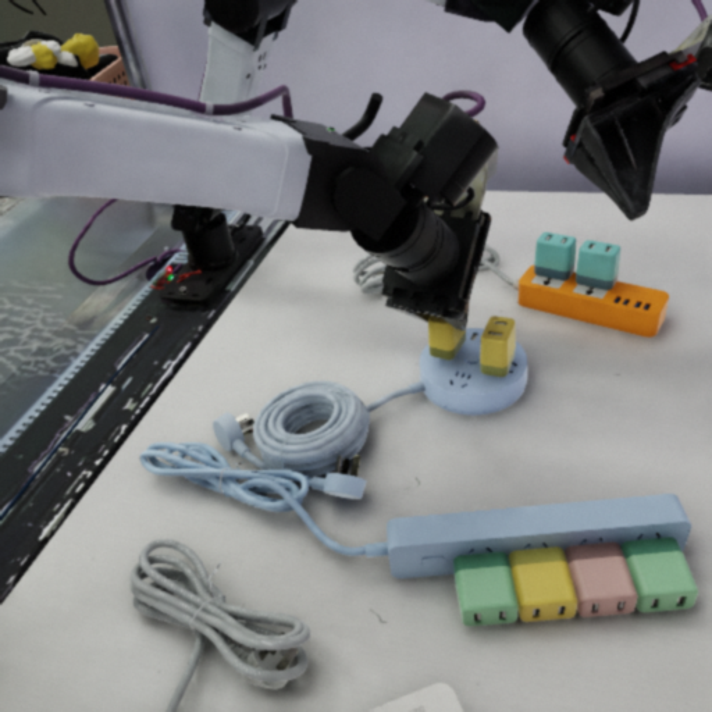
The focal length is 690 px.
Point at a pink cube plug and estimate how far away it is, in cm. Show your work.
Pixel: (605, 580)
Edges: (573, 585), (629, 572)
Span in the image = sqrt((629 - 573)^2 + (585 - 572)^2) = 57 px
Physical span: about 4.2 cm
Distance from the camera = focal length * physical span / span in the image = 690 * 4.2 / 57 = 50.8 cm
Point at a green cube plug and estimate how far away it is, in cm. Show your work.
Pixel: (669, 573)
Edges: (632, 581), (688, 566)
Span in the image = sqrt((688 - 632)^2 + (581 - 566)^2) = 58 px
Physical span: about 4.1 cm
Distance from the camera = focal length * physical span / span in the image = 690 * 4.1 / 58 = 48.8 cm
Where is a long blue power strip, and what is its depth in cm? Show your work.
Pixel: (422, 543)
Edges: (366, 551), (689, 522)
Span in the image = sqrt((689 - 366)^2 + (551 - 522)^2) = 324 px
Physical span: about 24.2 cm
Distance from the camera = focal length * physical span / span in the image = 690 * 24.2 / 324 = 51.5 cm
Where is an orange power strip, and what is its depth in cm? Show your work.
Pixel: (627, 298)
Edges: (516, 280), (664, 316)
Span in the image = sqrt((664 - 516)^2 + (316 - 280)^2) = 152 px
Physical span: about 16.5 cm
Distance from the camera = focal length * physical span / span in the image = 690 * 16.5 / 152 = 74.9 cm
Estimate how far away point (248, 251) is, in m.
0.98
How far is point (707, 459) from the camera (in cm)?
60.7
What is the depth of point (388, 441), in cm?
67.0
